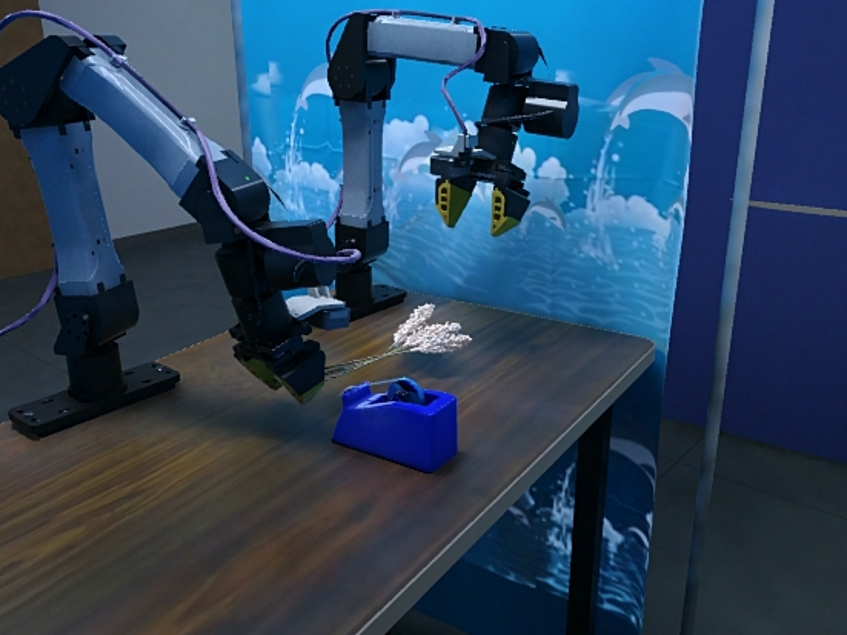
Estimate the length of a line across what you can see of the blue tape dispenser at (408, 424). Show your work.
True size ~ 13.7 cm
Edges: (342, 405), (458, 439)
Size in the image = sqrt((458 - 342)**2 + (439 - 405)**2) = 121 px
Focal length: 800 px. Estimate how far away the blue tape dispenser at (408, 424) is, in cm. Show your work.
Depth = focal length * true size / size in the image = 800 * 13.7 / 121 = 90.6 cm
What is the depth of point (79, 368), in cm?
97.7
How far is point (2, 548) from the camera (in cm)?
74.3
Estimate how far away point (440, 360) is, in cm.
116.4
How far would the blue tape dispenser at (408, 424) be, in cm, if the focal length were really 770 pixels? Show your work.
Depth = focal length * true size / size in the image = 770 * 13.7 / 121 = 87.2 cm
